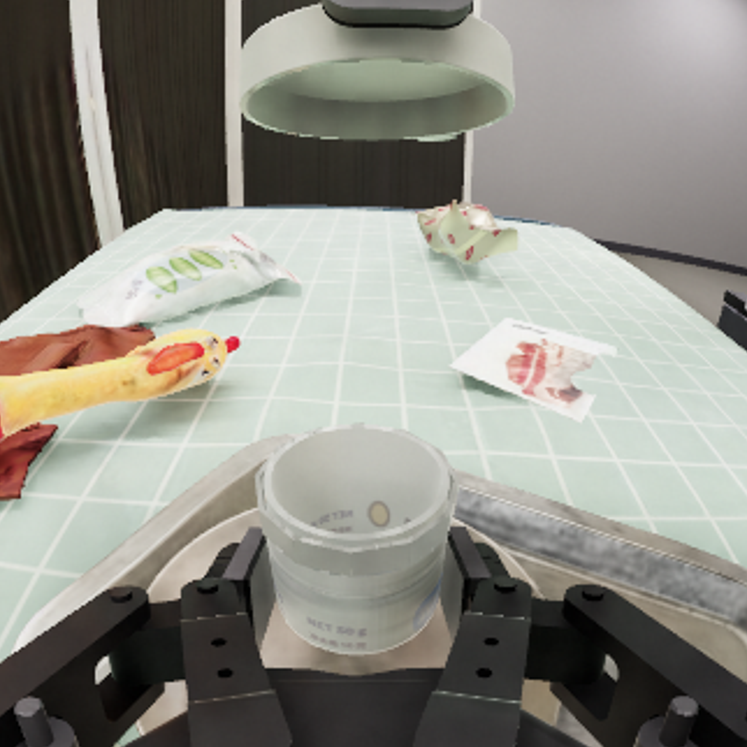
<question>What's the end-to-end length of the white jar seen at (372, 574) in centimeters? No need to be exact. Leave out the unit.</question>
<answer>6</answer>
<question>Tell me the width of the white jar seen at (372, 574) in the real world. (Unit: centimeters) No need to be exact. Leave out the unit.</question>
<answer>4</answer>
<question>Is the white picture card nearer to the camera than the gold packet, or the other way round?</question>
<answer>white picture card</answer>
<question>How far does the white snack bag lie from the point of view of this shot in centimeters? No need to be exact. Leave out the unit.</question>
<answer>43</answer>
